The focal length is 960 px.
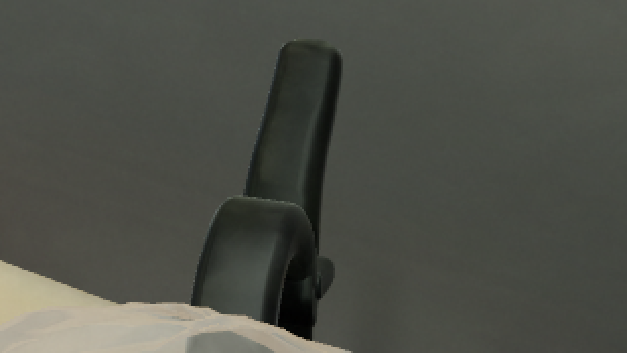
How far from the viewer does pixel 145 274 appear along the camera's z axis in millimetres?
698

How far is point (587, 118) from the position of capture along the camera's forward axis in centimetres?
50.4

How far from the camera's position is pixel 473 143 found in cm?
53.7

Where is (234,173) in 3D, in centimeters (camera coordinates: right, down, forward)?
(-5.1, -0.2, 62.1)

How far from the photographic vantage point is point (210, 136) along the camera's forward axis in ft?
2.026

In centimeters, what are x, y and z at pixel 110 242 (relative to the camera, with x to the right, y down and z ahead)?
(-14.9, 4.9, 70.1)

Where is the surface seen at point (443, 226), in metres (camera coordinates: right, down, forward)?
(0.073, 0.028, 0.568)

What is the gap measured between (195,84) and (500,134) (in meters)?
0.192

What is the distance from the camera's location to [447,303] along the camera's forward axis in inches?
23.19

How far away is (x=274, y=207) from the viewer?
270 mm

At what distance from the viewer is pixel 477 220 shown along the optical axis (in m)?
0.556

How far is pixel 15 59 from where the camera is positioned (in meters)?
0.669

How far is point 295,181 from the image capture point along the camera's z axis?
1.010 ft
